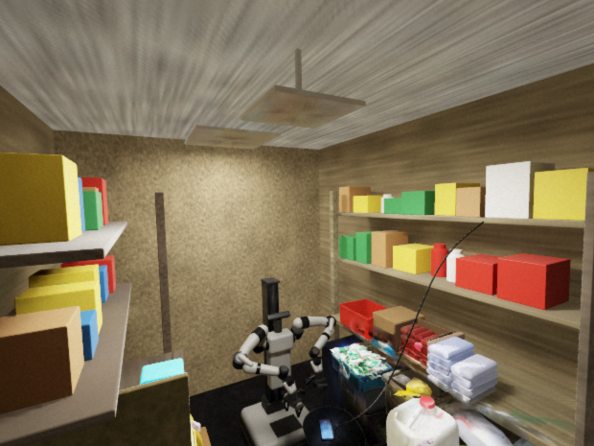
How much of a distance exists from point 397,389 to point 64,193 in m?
1.75

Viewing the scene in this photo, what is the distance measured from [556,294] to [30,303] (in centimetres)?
202.6

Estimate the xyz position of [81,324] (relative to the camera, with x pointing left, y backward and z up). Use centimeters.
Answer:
(65.7, -91.6, -31.0)

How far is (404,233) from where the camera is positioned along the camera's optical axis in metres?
2.13

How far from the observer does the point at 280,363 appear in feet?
7.13

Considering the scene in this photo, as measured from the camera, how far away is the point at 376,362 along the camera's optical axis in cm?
186.1

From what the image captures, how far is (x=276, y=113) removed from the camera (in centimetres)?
114.9

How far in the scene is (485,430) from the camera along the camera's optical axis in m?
1.35

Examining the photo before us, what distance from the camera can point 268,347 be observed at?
6.930 feet

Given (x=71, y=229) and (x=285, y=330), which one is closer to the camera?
(x=71, y=229)

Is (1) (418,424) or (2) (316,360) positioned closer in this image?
(1) (418,424)

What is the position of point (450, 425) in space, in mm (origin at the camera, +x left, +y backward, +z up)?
(-674, -1296, -885)

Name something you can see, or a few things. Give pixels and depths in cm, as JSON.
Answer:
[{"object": "yellow bag", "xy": [419, 387], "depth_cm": 159.1}, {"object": "red plastic basket", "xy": [353, 318], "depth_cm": 210.6}, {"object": "brown carton", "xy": [387, 319], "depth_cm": 184.8}]

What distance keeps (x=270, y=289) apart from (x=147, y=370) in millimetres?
960

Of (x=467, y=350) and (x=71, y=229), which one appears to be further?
(x=467, y=350)

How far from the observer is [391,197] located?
2.16m

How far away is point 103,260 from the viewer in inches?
63.34

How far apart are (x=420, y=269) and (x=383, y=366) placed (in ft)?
2.18
